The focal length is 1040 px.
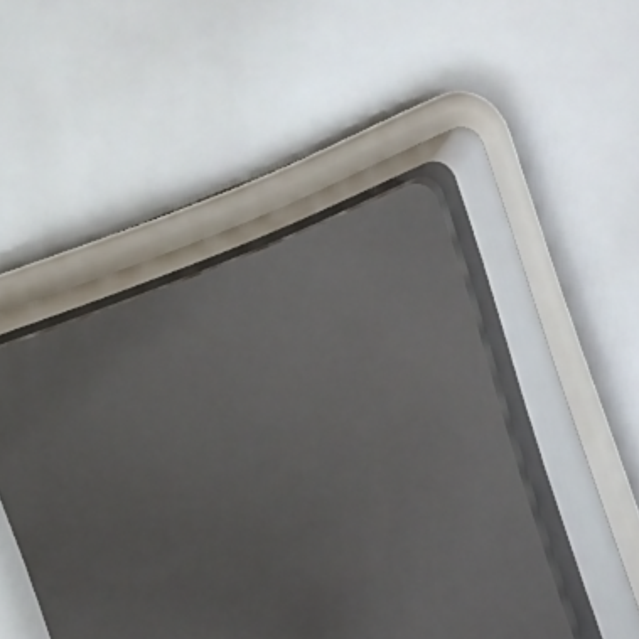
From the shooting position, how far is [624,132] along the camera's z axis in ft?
0.581

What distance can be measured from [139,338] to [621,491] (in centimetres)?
8.3

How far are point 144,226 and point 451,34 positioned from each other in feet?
0.202

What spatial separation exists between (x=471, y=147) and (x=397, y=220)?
19 mm

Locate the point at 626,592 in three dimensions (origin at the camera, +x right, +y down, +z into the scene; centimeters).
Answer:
(5.0, 4.4, 17.1)

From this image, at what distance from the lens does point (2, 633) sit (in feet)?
0.635

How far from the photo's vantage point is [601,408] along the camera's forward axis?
0.174 m

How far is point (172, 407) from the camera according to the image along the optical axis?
16.5 centimetres

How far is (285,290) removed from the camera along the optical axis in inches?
6.36

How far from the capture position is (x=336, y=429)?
0.162m

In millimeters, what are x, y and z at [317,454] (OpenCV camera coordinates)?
(0, 21, 163)

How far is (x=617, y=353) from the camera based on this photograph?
180 millimetres

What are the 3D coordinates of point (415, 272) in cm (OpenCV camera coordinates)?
(1.5, -0.7, 16.0)

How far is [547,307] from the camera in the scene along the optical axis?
171 mm

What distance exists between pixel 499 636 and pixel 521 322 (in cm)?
4.9

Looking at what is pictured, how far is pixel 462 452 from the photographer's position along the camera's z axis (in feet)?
0.528

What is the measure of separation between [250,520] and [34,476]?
36 mm

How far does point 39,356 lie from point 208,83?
5.6cm
